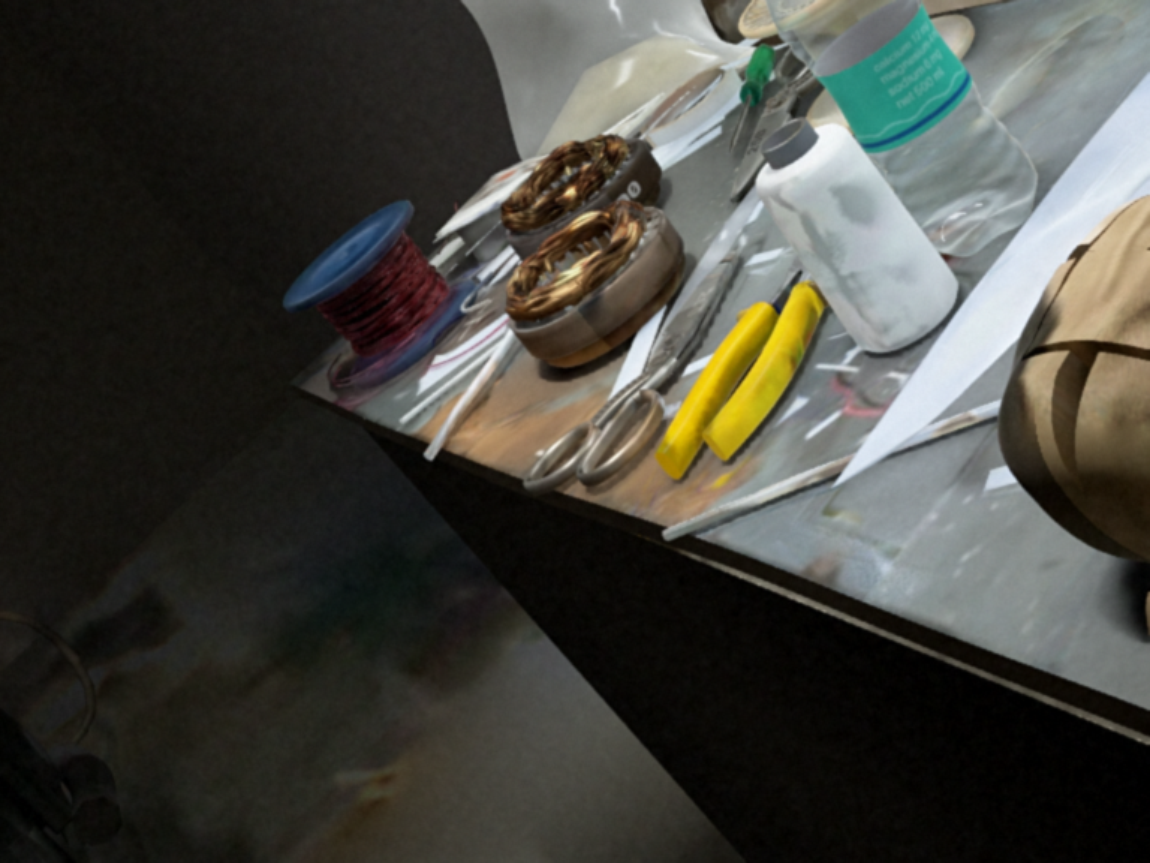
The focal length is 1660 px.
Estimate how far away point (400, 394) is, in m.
1.373
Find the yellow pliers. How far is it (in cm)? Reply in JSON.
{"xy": [762, 328], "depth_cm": 97.4}
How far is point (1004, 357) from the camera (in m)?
0.799
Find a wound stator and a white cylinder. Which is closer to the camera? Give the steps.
Wound stator: pixel (604, 271), depth ≈ 111.0 cm
White cylinder: pixel (881, 252), depth ≈ 84.6 cm
Depths: 84.6 < 111.0
Answer: white cylinder
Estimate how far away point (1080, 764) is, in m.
0.685
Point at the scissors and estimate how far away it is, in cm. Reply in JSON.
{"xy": [593, 445], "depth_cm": 100.2}
